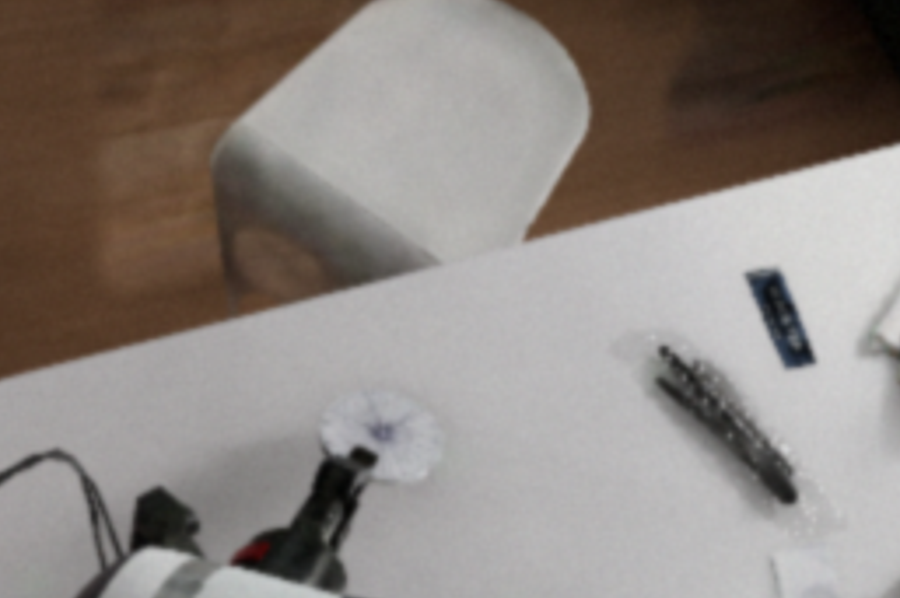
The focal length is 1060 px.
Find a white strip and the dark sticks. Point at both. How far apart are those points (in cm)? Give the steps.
White strip: at (807, 596), depth ≈ 93.8 cm
Dark sticks: at (751, 463), depth ≈ 97.0 cm
Difference in the image plane ≈ 12.3 cm
Depth difference = 97.0 − 93.8 = 3.2 cm
Distance = √(difference in the image plane² + depth difference²) = √(12.3² + 3.2²) = 12.7 cm
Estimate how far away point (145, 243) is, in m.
1.752
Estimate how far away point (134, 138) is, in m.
1.830
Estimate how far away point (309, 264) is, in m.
1.253
